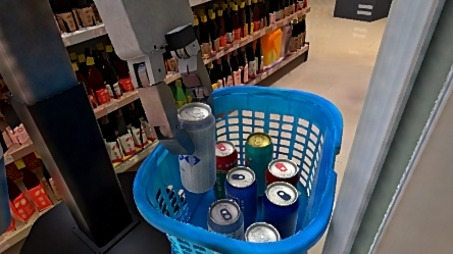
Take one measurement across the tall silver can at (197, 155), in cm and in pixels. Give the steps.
Actual size ≈ 16.0 cm
Edges: (196, 103), (198, 192)
Size in the image = sqrt((198 - 196)^2 + (192 - 103)^2) = 89 px
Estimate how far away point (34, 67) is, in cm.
58.6
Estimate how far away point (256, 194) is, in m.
0.560
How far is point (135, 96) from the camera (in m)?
1.351
